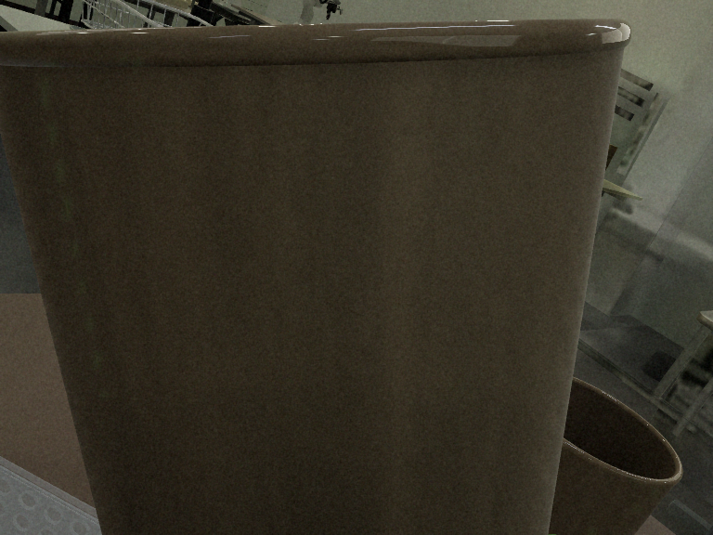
1. The dish rack at pixel (136, 13) or the point at (394, 253), which one's closer? Format: JSON
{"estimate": "point at (394, 253)"}
2. How far are the point at (245, 528) and the dish rack at pixel (136, 13) from each other in cm? Format: JSON
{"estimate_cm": 154.2}
3. How far do you reckon the point at (394, 253) is from the point at (218, 278) in cm? Format: JSON
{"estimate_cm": 1.8}
4. Depth estimate for the point at (245, 528), please. Give it in cm. Format: JSON
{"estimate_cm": 8.5}
5. Find the distance between the point at (368, 115) and the camera. Give it in cm. Format: JSON
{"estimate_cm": 6.6}
6. Distance of the point at (218, 278) from the lens in cm? Format: JSON
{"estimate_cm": 7.2}
7. How far away from the viewer does the point at (73, 206) sit in cm? Format: JSON
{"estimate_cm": 7.6}
8. How far is the point at (367, 54) from me, looking through this camera in cm? Format: JSON
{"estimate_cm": 6.4}
